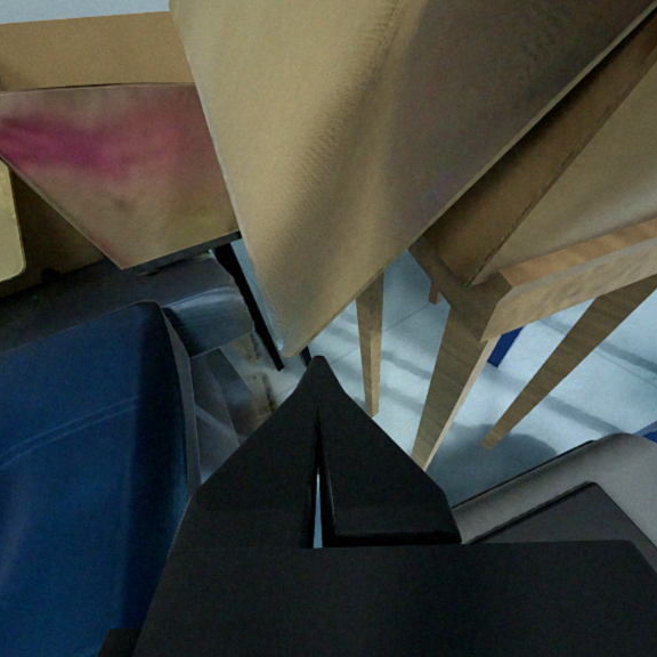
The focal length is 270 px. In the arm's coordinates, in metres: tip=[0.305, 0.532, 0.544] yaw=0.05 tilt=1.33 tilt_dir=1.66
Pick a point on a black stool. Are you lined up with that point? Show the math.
Black stool: at (219, 248)
Going straight down, the gripper lands at: (363, 521)
Offset right in the image ≈ -0.198 m
Offset up in the image ≈ 0.352 m
Image right, in the arm's axes = (cos(yaw), sin(yaw)) = (cos(0.05), sin(0.05)) = (0.999, 0.050)
Image up, in the arm's axes = (-sin(yaw), cos(yaw)) = (-0.050, 0.999)
Move = offset right × image right + offset up × image up = -0.198 × (0.999, 0.050) + 0.352 × (-0.050, 0.999) = (-0.215, 0.342) m
Target = tip + move = (0.305, 0.532) + (-0.215, 0.342) = (0.090, 0.874) m
Distance to move = √((-0.215)² + 0.342²) = 0.404 m
Lined up (within 0.02 m)? 0.404 ≥ 0.02, so no
